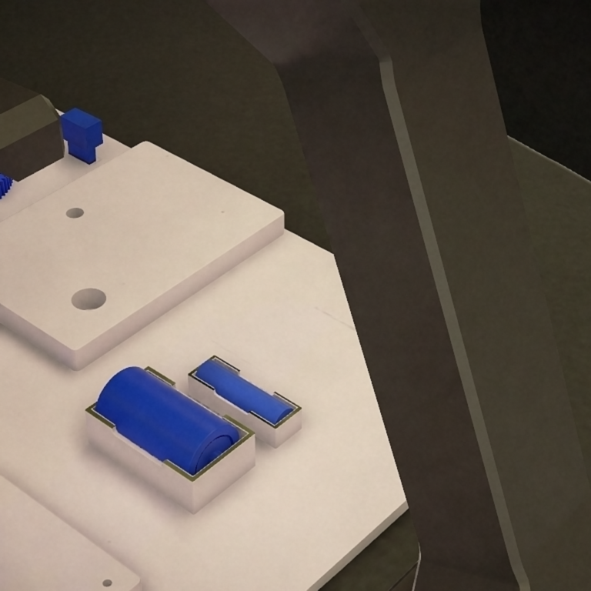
Looking at this photo, is the large blue cylinder @ column 135, row 401 farther from the camera than the small blue block @ column 90, row 136? Return a boolean.
Answer: False
Looking at this photo, is the spot at pixel column 88, row 120 farther from the camera than the spot at pixel column 178, row 427? Return a boolean.
Answer: True
Looking at this photo, is the spot at pixel column 175, row 570 farther from the camera than the spot at pixel column 273, row 173? Return a boolean.
Answer: False
Looking at this photo, is the spot at pixel column 315, row 181 farther from the camera than the spot at pixel column 297, row 206? Return a boolean.
Answer: False
What is the depth value of the spot at pixel column 451, row 456?
Answer: 36.9 cm.
